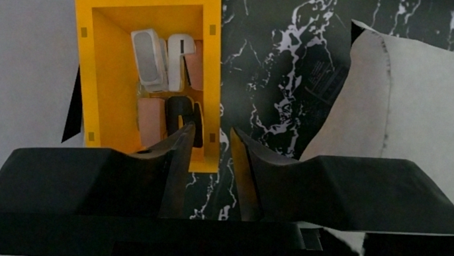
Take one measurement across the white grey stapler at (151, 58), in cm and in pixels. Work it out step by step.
Actual size ≈ 6.7 cm
Endpoints: (146, 29), (157, 92)
Size in pixels = √((157 - 146)² + (92 - 29)²) = 64 px
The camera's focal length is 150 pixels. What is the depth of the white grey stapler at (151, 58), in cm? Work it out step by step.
Depth = focal length · actual size / size in pixels = 150 · 6.7 / 64 = 15.7 cm
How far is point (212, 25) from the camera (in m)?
0.12
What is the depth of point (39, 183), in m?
0.03
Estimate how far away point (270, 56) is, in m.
0.19
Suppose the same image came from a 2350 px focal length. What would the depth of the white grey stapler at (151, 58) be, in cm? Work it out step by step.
Depth = focal length · actual size / size in pixels = 2350 · 6.7 / 64 = 246.0 cm
